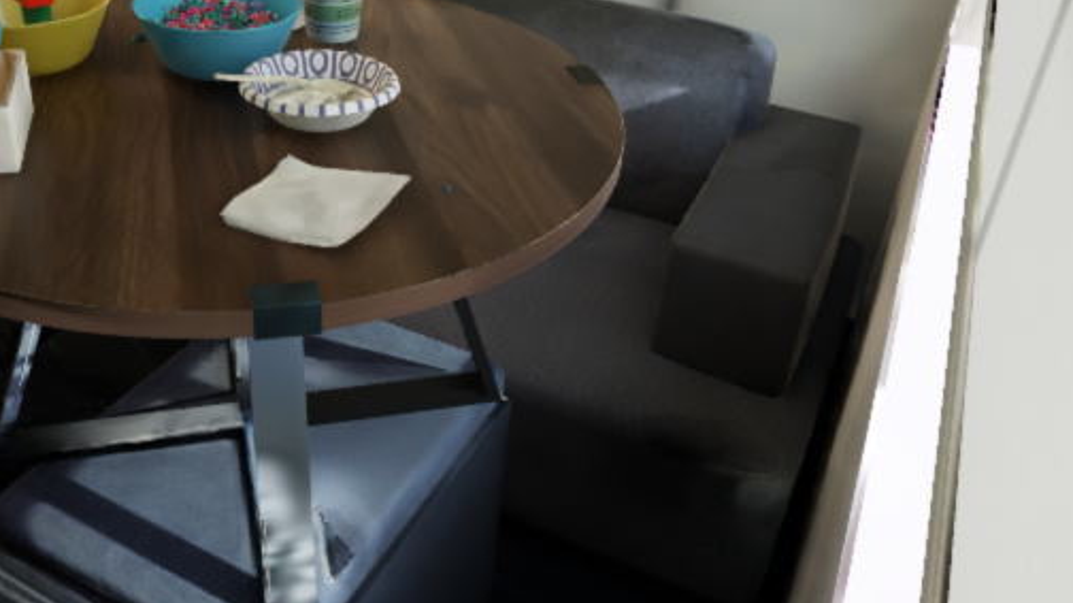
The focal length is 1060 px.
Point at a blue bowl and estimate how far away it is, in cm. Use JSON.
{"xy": [220, 52], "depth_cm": 105.4}
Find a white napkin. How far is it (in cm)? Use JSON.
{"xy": [292, 192], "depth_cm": 87.6}
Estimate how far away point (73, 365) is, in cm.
234.9
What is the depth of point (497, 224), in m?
0.872
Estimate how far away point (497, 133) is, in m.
1.024
